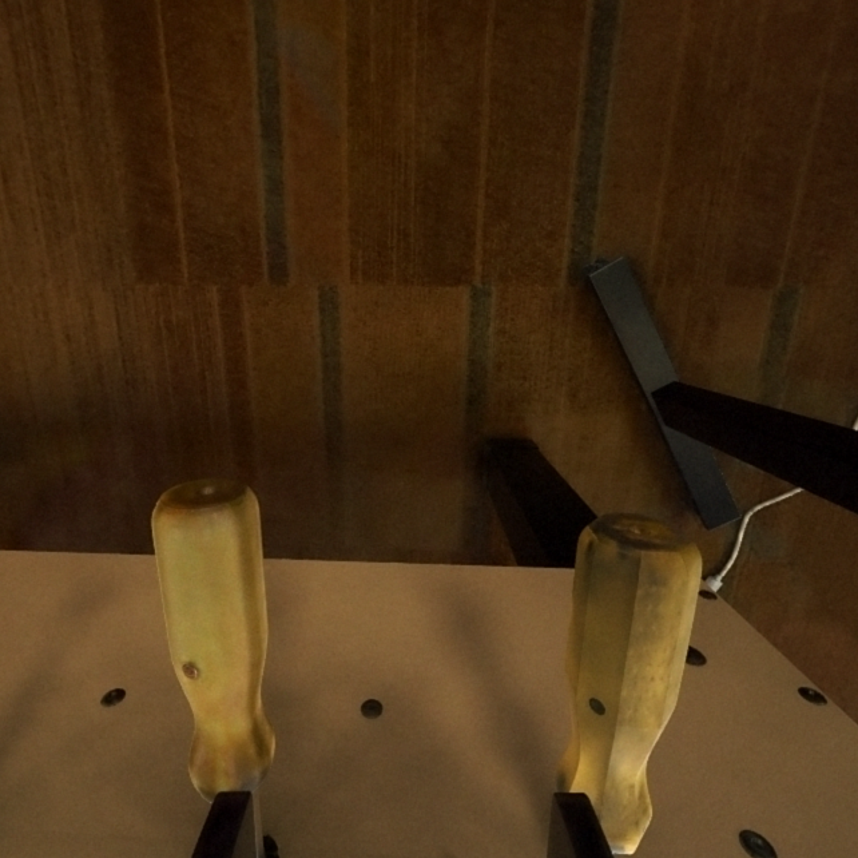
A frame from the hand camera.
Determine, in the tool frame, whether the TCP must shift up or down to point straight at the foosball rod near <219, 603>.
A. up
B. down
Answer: A.
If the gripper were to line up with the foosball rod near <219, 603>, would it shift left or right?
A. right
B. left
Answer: B.
